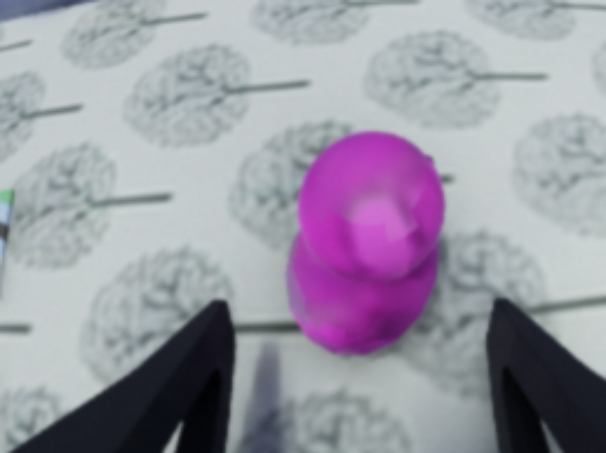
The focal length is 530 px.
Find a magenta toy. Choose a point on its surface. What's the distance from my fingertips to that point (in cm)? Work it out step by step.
Where the fingertips would meet: at (360, 321), depth ≈ 11.2 cm
Magenta toy: at (386, 275), depth ≈ 12.0 cm
Ahead = object depth − fingertip depth = 12.0 − 11.2 = 0.8 cm
Right of the fingertips ≈ 0.6 cm
Down from the fingertips ≈ -0.9 cm
Straight-line distance = √(ahead² + right² + down²) = √(0.8² + 0.6² + (-0.9)²) = 1.3 cm
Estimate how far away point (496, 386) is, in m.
0.10
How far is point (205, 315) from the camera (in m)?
0.10
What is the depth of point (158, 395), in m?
0.07
